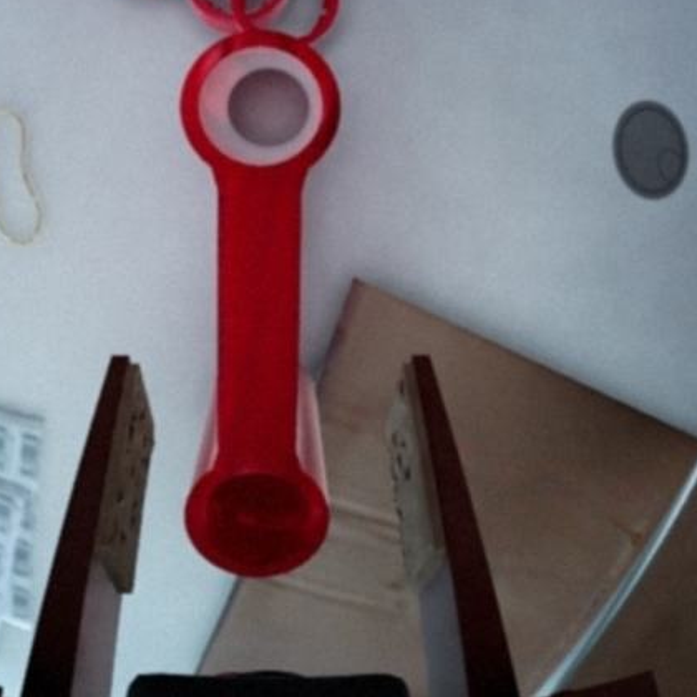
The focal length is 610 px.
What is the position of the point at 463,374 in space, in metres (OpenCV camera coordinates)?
(0.047, 0.011, 0.251)

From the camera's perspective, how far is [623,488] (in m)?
0.277

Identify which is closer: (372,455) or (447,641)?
(447,641)

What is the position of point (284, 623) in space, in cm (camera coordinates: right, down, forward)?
(-2.6, 13.0, 26.9)

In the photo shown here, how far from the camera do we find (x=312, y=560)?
0.860ft

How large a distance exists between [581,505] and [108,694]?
0.787ft

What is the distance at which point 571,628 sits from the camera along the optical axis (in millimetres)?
295

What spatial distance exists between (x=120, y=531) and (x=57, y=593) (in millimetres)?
17

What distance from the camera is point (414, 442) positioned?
107mm

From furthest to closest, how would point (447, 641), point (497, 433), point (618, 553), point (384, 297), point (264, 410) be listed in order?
point (618, 553), point (497, 433), point (384, 297), point (264, 410), point (447, 641)

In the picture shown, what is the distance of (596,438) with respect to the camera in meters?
0.268

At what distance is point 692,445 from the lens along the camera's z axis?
279mm

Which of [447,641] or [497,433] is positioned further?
[497,433]

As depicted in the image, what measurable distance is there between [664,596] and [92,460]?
28.0 centimetres

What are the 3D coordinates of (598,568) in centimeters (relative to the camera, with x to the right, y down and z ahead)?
(12.8, 11.5, 28.7)

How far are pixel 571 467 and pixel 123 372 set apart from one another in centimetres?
22.2

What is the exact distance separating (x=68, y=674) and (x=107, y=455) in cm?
3.8

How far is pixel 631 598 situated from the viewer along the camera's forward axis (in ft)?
0.965

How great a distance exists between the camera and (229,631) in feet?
0.876

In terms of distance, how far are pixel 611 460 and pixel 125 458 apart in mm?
240

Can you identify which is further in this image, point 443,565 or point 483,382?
point 483,382

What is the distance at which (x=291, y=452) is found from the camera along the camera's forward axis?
0.168 m

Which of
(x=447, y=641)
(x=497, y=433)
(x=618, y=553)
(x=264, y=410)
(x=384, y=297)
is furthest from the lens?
(x=618, y=553)
